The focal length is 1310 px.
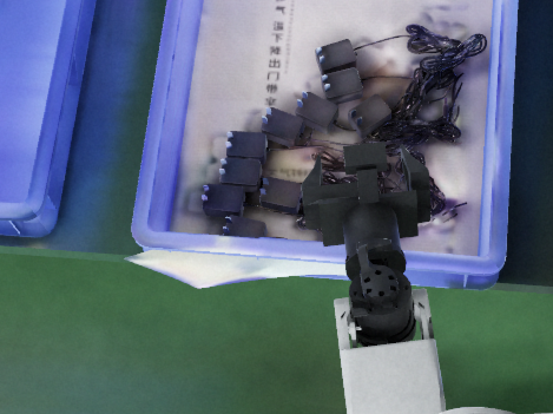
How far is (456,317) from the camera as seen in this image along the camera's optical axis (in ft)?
7.588

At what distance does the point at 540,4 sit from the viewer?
1.671 meters

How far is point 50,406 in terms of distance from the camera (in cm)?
231.4

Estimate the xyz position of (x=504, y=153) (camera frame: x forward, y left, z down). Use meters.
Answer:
(1.509, -0.265, -0.062)

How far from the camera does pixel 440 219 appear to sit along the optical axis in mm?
1575

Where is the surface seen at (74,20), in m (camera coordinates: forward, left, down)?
(1.610, 0.245, -0.227)

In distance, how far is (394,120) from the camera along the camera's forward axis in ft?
5.260

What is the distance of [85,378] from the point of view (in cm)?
232.7

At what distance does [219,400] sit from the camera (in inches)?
90.35

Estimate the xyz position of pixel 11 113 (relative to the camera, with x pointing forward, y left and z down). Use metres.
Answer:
(1.666, 0.332, -0.117)

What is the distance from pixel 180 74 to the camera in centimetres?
162.4

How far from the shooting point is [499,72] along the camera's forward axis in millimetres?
1545

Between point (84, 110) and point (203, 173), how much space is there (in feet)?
0.585
